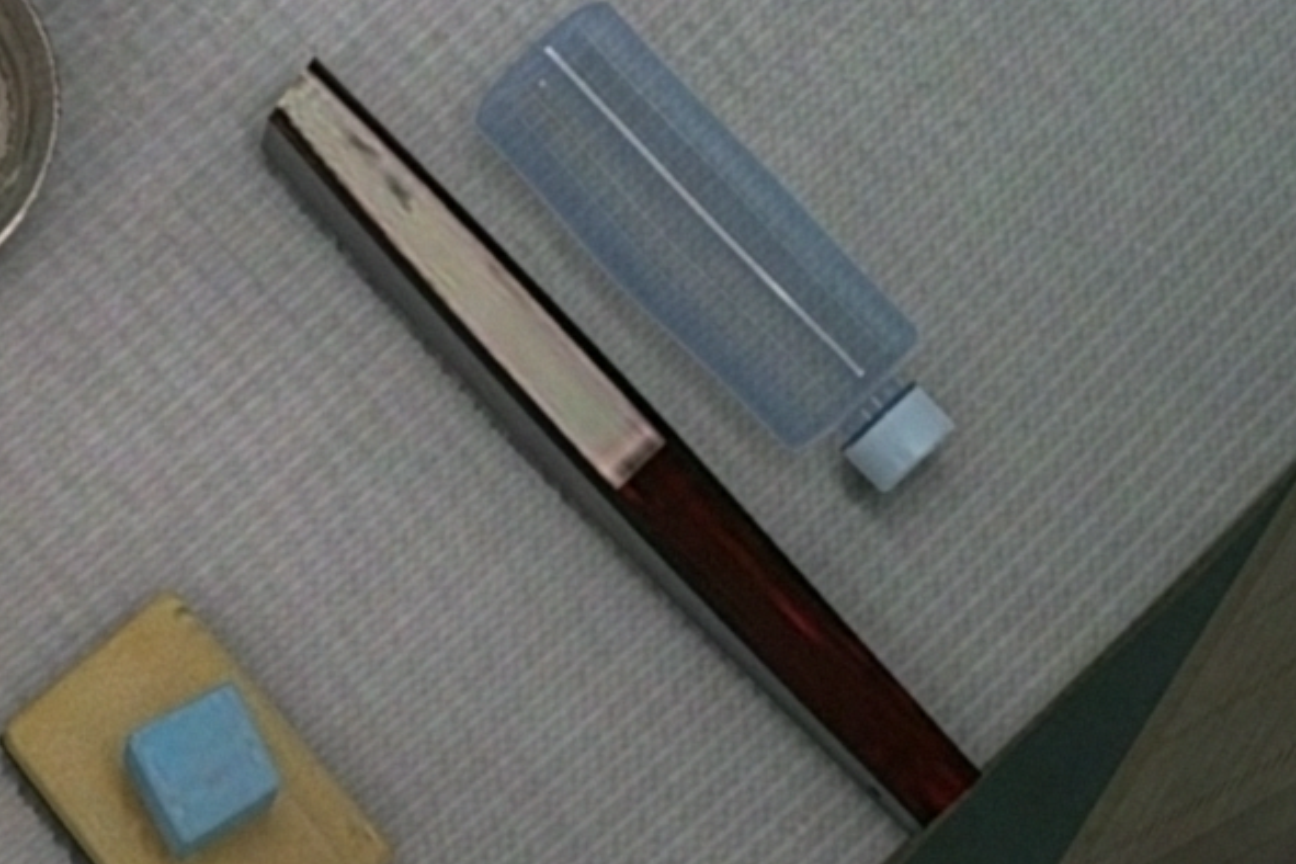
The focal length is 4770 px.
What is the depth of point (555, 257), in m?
1.56
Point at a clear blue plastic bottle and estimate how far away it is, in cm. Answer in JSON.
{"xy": [630, 185], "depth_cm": 151.2}
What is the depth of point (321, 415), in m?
1.54
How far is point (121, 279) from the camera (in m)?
1.56
